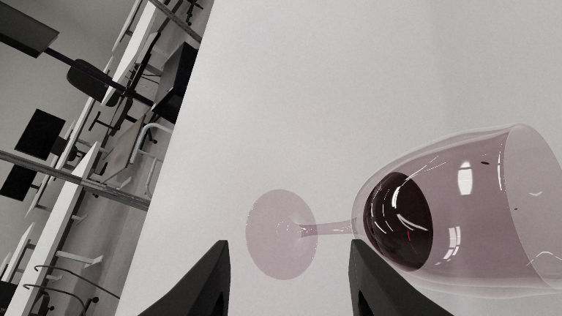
1. Estimate the distance from the camera to the wine glass near (x=467, y=213).
[1] 873 millimetres [2] 151 millimetres [3] 487 millimetres [4] 271 millimetres
2
2. Between the spot at pixel (x=338, y=305) and the wine glass near (x=467, y=213), what's the distance?
[1] 41 millimetres [2] 81 millimetres [3] 21 millimetres [4] 162 millimetres
4
3. distance the spot at pixel (x=424, y=290) and the spot at pixel (x=312, y=298)
[1] 48 millimetres [2] 23 millimetres [3] 11 millimetres [4] 101 millimetres
4
